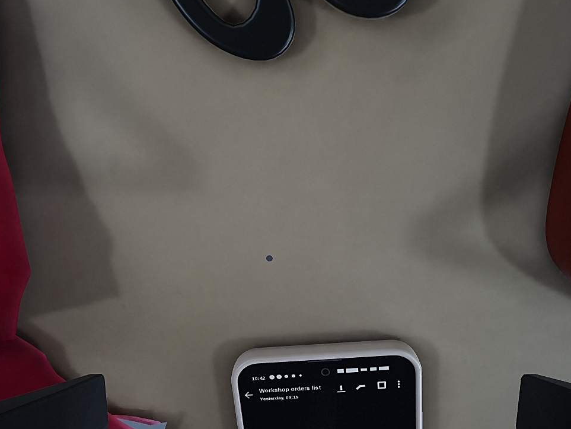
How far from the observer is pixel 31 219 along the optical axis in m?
0.189

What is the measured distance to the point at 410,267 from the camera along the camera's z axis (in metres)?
0.190

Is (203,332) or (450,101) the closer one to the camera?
(450,101)

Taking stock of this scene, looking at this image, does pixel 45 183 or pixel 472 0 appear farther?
pixel 45 183

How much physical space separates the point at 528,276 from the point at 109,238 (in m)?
0.171

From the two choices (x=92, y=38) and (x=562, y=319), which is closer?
(x=92, y=38)

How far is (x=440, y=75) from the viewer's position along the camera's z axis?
0.168m

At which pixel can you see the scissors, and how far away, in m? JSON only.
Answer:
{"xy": [277, 38], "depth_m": 0.157}

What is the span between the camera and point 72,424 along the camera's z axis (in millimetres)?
85

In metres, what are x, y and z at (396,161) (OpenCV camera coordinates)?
(0.043, -0.020, 0.178)

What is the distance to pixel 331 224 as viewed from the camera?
18.6 cm

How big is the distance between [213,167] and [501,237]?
117 mm

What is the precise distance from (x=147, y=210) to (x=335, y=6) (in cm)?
10.3

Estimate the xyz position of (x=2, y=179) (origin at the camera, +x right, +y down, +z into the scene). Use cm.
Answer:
(-9.9, -1.2, 16.4)

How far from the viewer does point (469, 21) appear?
0.162 metres

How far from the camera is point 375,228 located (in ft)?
0.609

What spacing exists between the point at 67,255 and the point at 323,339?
0.113 metres

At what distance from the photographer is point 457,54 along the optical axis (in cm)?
16.6
